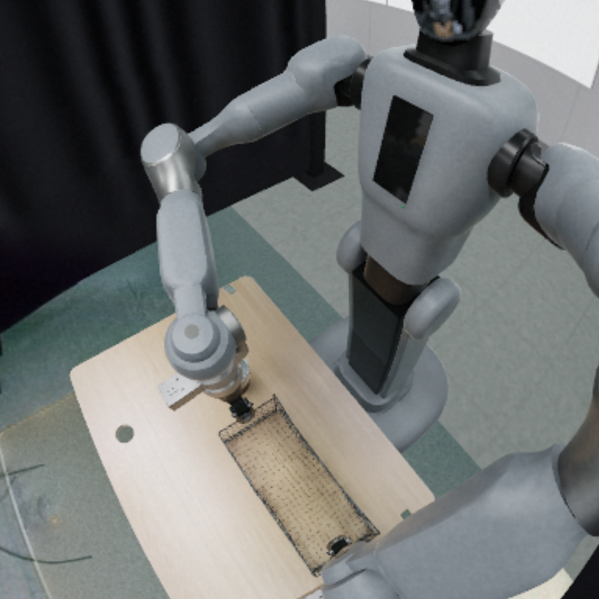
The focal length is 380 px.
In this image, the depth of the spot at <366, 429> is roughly 85.8 cm.
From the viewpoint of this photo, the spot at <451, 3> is 32.9 cm away.
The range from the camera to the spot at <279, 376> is 93.2 cm.
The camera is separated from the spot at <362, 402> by 125.5 cm.
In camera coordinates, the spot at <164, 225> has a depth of 51.7 cm.
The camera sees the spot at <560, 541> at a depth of 17.4 cm.
